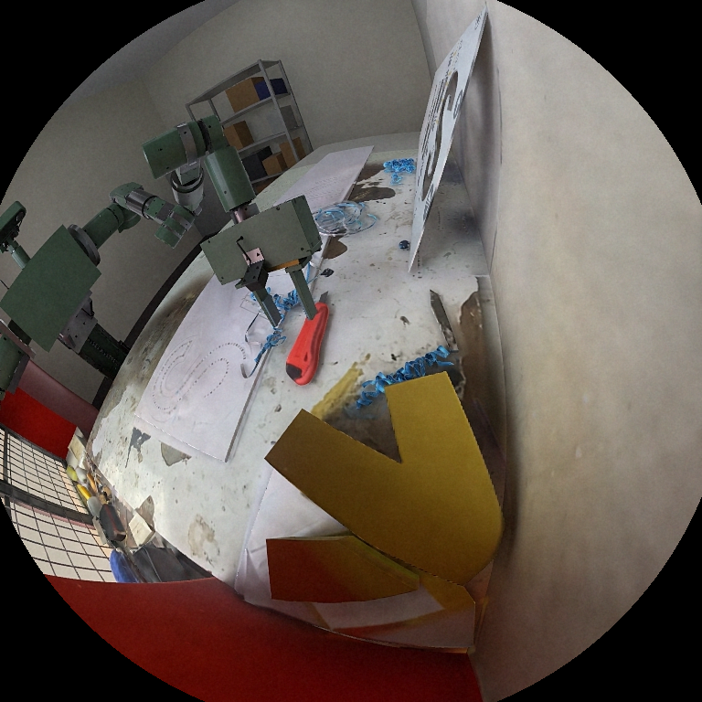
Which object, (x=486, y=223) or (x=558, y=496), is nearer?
(x=558, y=496)

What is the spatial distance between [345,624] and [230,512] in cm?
21.4

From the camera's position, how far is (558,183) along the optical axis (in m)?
0.12

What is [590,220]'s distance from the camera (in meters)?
0.10

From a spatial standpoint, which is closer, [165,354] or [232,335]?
[232,335]

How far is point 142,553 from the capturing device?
0.829 feet

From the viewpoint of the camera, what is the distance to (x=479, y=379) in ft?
1.06

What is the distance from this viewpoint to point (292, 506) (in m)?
0.28

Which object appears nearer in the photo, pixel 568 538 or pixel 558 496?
pixel 568 538

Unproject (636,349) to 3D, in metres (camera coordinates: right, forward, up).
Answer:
(0.129, 0.067, 0.001)

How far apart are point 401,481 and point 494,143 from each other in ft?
1.49

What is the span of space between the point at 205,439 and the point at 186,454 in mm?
56

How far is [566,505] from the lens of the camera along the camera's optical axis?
0.10 m

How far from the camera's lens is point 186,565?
29.7cm

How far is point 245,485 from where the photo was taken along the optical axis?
312mm

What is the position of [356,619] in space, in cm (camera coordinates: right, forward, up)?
(0.6, 17.6, -29.0)

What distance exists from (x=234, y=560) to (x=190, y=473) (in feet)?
0.53
